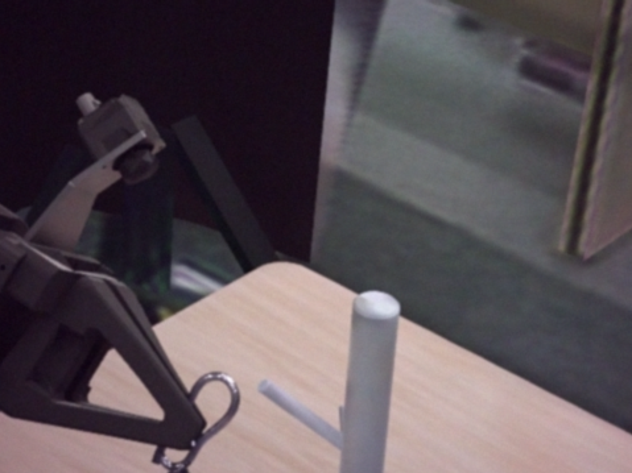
Could you check if the key fob keychain @ [157, 460] is closer to the camera than 2000 mm? Return a boolean. True
Could you check if the pale blue-grey stand @ [366, 453] is closer to the camera than 460 mm? Return a boolean. False
Could you check if the spot at [385, 298] is closer to the camera than 1000 mm? Return a boolean. True
Could you check if the spot at [374, 384] is closer to the camera than 400 mm? Return a boolean. False
